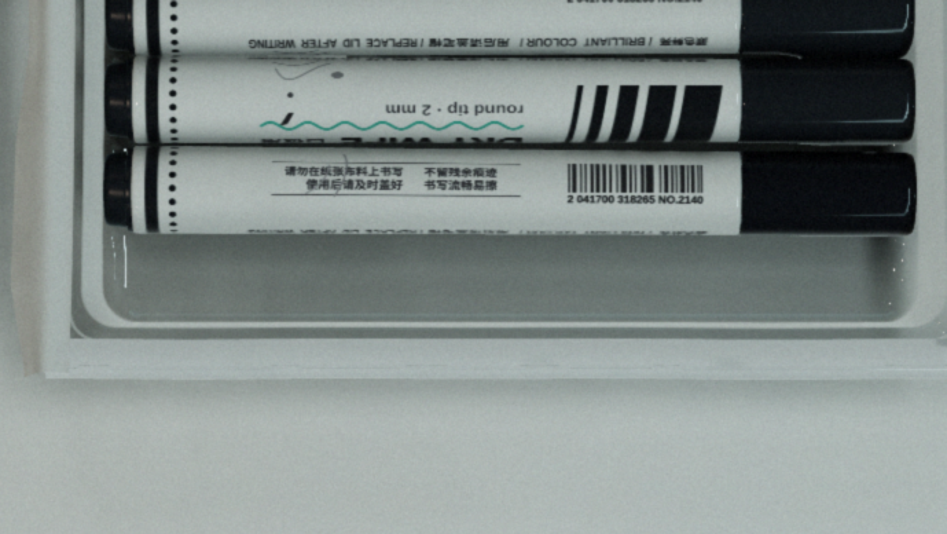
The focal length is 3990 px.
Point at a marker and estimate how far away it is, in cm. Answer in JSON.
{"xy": [364, 87], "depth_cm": 69.9}
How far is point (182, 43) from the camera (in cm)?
70.3
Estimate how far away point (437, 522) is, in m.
0.711
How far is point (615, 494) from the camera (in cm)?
71.1
